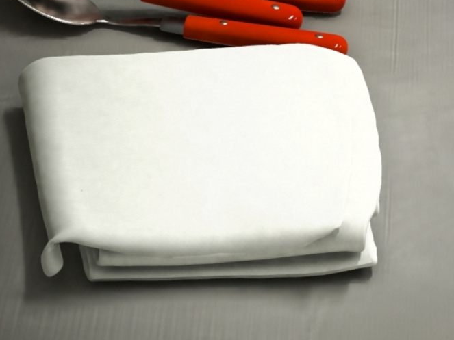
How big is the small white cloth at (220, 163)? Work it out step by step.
Actual size ≈ 16.4 cm
Edge pixels: (34, 174), (380, 155)
Size in the image = √((380 − 34)² + (174 − 155)²) = 347 px
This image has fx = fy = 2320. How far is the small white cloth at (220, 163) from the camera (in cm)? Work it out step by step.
Depth = focal length × actual size ÷ size in the image = 2320 × 16.4 ÷ 347 = 109.6 cm
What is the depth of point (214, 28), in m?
1.21
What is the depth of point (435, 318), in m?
1.06
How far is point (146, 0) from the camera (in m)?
1.22
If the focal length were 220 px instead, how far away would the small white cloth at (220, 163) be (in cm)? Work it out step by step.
Depth = focal length × actual size ÷ size in the image = 220 × 16.4 ÷ 347 = 10.4 cm
